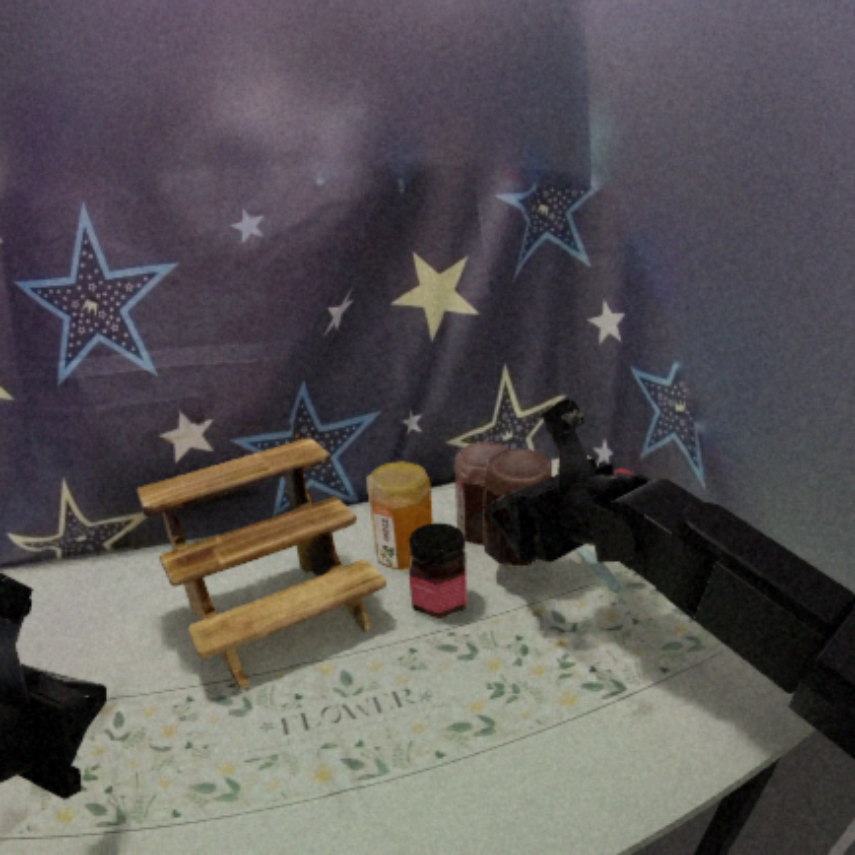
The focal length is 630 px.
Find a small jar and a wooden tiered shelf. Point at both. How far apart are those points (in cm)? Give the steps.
Small jar: at (426, 588), depth: about 61.3 cm
Wooden tiered shelf: at (245, 627), depth: about 54.2 cm
Gap across the image: about 17.0 cm
Depth gap = 61.3 - 54.2 = 7.1 cm
Total distance = sqrt(gap across the image^2 + depth gap^2) = sqrt(17.0^2 + 7.1^2) = 18.4 cm
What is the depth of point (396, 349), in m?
0.81
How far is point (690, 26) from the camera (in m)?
0.59
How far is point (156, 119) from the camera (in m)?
0.60
